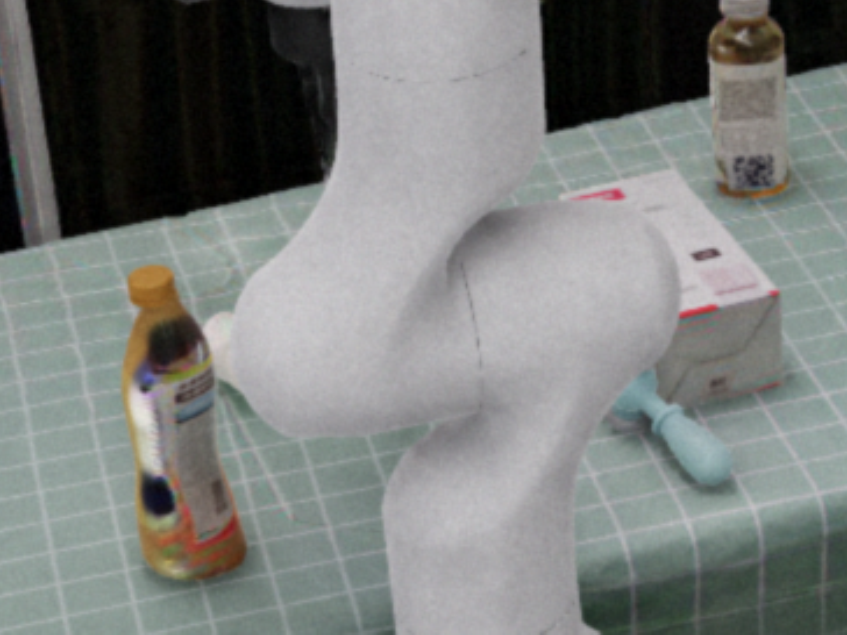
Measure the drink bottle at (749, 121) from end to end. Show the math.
Physical span ≈ 15.3 cm
Endpoints: (745, 21), (753, 197)
Span in the image = sqrt((753 - 745)^2 + (197 - 21)^2) = 176 px
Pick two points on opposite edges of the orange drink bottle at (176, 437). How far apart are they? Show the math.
Physical span ≈ 5.7 cm
Endpoints: (133, 445), (216, 430)
Span in the image = sqrt((216 - 133)^2 + (445 - 430)^2) = 84 px
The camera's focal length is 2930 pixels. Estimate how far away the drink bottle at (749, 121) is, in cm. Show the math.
Distance from the camera = focal length * physical span / span in the image = 2930 * 15.3 / 176 = 254.7 cm
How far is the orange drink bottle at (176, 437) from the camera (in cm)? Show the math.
Distance from the camera = focal length * physical span / span in the image = 2930 * 5.7 / 84 = 198.8 cm
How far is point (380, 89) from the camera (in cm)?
151.3
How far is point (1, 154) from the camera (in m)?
2.621
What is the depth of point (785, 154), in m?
2.434
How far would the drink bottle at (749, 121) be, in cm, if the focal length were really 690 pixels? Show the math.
Distance from the camera = focal length * physical span / span in the image = 690 * 15.3 / 176 = 60.0 cm
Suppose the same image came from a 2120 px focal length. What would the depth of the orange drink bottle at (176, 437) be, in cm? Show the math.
Distance from the camera = focal length * physical span / span in the image = 2120 * 5.7 / 84 = 143.9 cm
